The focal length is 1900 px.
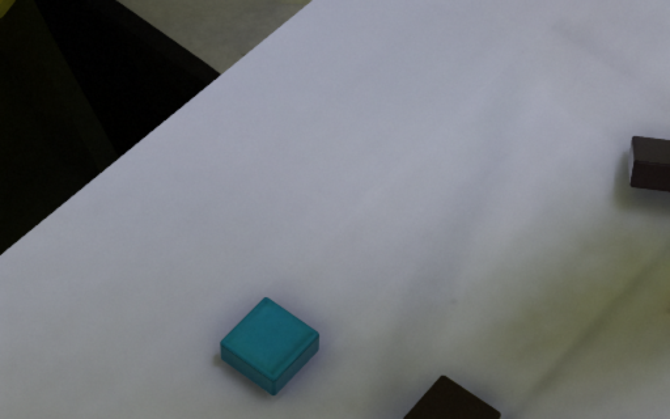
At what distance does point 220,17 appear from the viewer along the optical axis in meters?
1.377

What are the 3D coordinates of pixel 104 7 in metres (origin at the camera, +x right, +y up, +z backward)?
(-0.168, 0.147, -1.385)

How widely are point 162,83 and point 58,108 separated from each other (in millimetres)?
86

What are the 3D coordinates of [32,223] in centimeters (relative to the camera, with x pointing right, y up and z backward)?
(-21.4, -1.0, -134.7)

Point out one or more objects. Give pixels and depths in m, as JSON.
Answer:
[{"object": "teal block", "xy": [258, 343], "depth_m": 0.768}]

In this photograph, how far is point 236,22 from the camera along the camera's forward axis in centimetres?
137.2

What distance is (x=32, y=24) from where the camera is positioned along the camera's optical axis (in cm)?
129.6

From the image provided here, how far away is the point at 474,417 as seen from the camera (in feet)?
2.456

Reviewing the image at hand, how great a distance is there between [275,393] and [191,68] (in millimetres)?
621

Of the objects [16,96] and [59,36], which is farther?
[59,36]

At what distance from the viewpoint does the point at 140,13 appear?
1.376 m

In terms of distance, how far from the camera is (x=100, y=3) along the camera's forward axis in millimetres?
1386

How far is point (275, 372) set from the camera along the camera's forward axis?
76.0cm

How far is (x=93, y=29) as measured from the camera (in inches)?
54.99

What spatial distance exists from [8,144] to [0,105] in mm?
29

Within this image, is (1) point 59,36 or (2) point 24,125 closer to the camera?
(2) point 24,125

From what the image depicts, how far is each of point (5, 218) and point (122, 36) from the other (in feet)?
0.524
